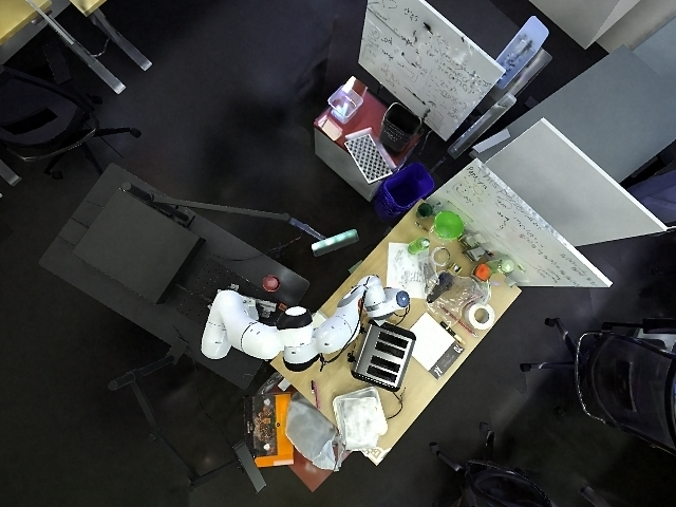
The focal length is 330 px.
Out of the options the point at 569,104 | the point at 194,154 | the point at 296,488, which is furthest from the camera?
the point at 194,154

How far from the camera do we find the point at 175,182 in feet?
8.121

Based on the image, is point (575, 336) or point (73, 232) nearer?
point (73, 232)

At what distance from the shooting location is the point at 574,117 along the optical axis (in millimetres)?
1895

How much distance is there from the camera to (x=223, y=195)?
248.4 cm

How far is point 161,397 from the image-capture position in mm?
2304

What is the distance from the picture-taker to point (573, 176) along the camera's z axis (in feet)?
4.637

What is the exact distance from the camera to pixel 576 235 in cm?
167.6

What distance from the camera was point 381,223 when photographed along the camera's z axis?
8.299 ft

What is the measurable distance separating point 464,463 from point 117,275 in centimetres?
252.9

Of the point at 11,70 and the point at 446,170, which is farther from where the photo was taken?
the point at 446,170

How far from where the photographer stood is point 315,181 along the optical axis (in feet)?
8.322

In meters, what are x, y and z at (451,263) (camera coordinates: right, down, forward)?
(0.599, 0.053, 1.742)

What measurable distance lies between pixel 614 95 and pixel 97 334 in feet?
11.956

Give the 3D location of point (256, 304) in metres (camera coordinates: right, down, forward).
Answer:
(-0.392, 0.245, 1.582)

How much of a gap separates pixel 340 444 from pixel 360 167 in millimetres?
1475

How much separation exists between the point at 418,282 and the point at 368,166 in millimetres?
745
